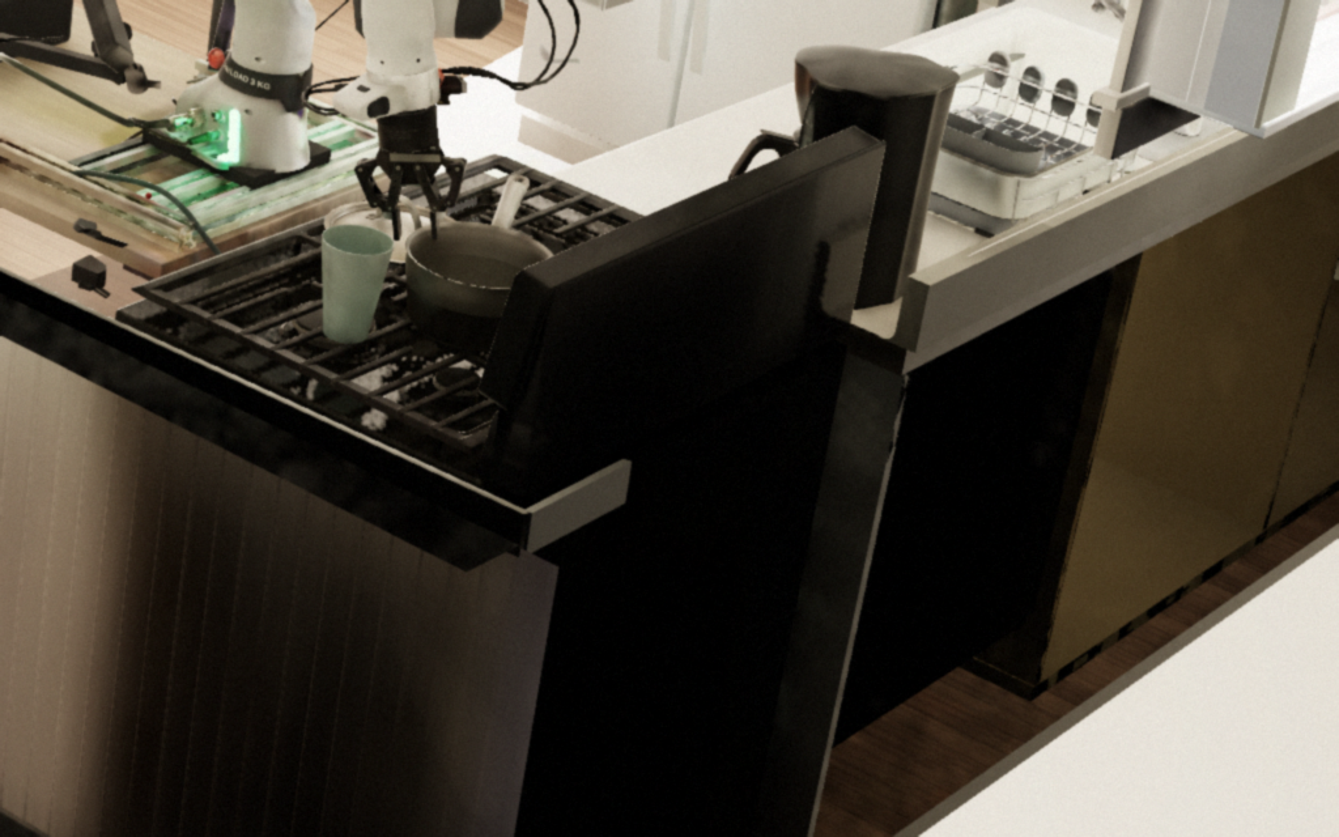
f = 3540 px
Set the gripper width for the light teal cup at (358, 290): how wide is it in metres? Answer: about 0.07 m
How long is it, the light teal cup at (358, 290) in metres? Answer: about 0.14 m
